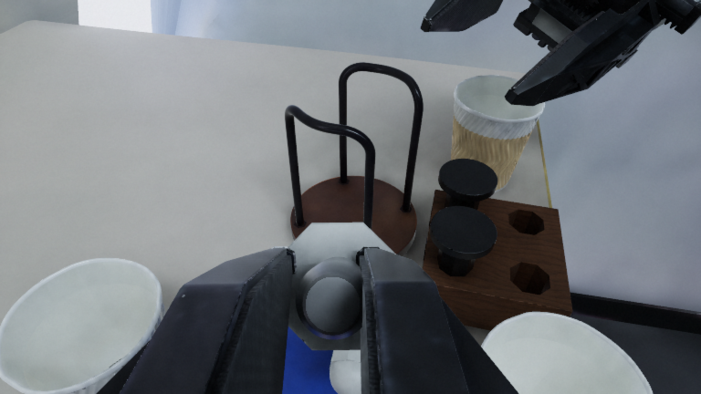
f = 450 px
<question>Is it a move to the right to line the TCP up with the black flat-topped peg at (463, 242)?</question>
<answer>Yes.</answer>
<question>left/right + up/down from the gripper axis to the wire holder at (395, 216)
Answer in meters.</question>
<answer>0.039 m to the right and 0.127 m down.</answer>
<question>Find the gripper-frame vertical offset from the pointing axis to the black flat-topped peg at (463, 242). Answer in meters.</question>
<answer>0.094 m down.</answer>
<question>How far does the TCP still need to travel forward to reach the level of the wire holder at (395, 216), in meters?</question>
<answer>0.265 m.</answer>
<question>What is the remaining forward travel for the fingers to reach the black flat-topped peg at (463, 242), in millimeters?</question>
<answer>166 mm.</answer>
